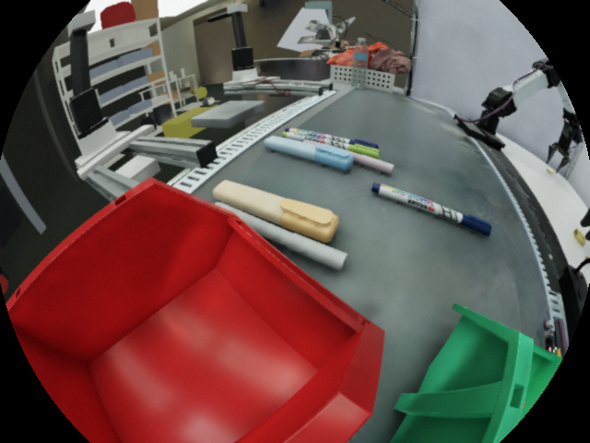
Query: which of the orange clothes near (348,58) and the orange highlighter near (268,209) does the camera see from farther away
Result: It would be the orange clothes.
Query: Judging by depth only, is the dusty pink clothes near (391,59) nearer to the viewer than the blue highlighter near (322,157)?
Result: no
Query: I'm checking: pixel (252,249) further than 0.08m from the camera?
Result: yes
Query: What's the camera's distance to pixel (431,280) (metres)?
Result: I'd say 0.128m.
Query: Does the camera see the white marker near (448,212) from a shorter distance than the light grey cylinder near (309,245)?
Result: no
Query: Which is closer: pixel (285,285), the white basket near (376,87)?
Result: That's pixel (285,285).
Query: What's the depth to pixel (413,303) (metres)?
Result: Roughly 0.117m.
